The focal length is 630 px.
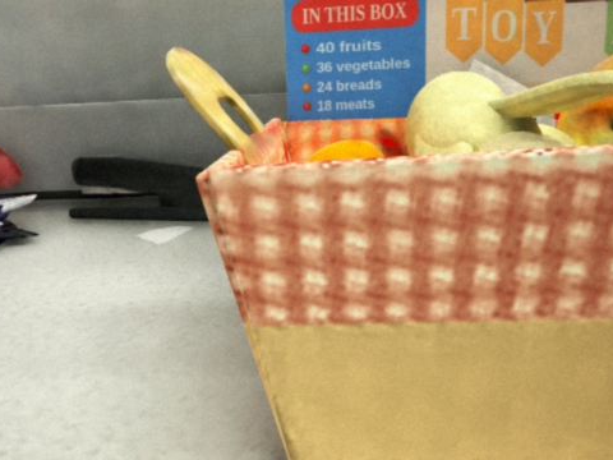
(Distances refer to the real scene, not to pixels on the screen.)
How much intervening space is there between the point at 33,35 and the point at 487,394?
57.2 cm

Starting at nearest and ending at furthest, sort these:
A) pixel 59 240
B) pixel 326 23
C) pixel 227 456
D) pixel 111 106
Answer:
pixel 227 456 < pixel 326 23 < pixel 59 240 < pixel 111 106

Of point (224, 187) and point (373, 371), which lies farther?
point (373, 371)

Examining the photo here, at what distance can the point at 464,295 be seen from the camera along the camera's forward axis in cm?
16.1

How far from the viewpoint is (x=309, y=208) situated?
152mm

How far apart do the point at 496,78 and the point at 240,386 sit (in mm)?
181

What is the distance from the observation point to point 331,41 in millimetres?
317

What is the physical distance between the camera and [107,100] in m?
0.61

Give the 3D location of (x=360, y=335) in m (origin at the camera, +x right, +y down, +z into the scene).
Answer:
(0.014, 0.028, 0.168)

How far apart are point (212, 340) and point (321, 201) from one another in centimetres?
16.6

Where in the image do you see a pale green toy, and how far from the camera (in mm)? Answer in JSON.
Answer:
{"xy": [460, 100], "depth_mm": 249}

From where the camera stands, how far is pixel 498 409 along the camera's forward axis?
0.582 feet

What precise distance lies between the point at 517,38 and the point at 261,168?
0.22 meters

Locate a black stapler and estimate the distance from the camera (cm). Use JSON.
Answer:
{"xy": [178, 201], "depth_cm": 54.1}

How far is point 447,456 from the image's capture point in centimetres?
18.6

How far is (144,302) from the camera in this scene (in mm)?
354

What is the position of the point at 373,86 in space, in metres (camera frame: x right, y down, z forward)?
(0.034, -0.073, 0.322)

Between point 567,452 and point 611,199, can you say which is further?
point 567,452

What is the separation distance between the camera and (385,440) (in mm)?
184
